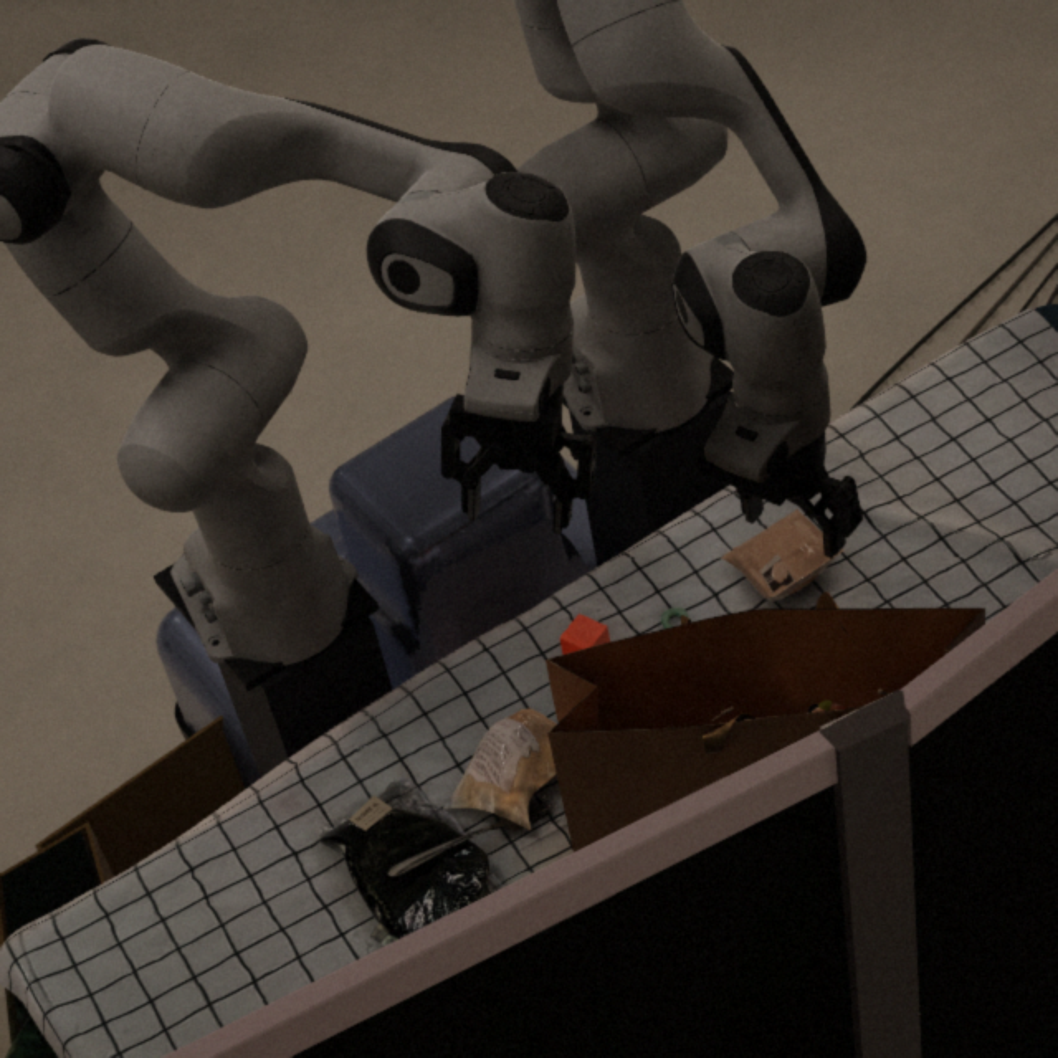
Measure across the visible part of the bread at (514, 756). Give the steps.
True size ≈ 11.5 cm
Endpoints: (489, 811), (535, 711)
Size in the image = √((535 - 489)² + (811 - 711)²) = 110 px
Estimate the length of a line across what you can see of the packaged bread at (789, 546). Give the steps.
True size ≈ 9.6 cm
Endpoints: (752, 584), (813, 523)
Size in the image = √((813 - 752)² + (584 - 523)²) = 86 px
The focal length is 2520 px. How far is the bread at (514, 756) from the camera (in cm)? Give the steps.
Distance = focal length · true size / size in the image = 2520 · 11.5 / 110 = 263.5 cm
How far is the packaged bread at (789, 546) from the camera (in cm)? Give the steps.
Distance = focal length · true size / size in the image = 2520 · 9.6 / 86 = 281.3 cm
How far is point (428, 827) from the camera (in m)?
2.51
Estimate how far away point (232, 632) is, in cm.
267.8
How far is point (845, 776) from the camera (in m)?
1.25
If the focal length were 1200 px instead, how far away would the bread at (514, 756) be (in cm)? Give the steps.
Distance = focal length · true size / size in the image = 1200 · 11.5 / 110 = 125.5 cm
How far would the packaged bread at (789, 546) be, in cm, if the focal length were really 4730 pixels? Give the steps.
Distance = focal length · true size / size in the image = 4730 · 9.6 / 86 = 528.0 cm
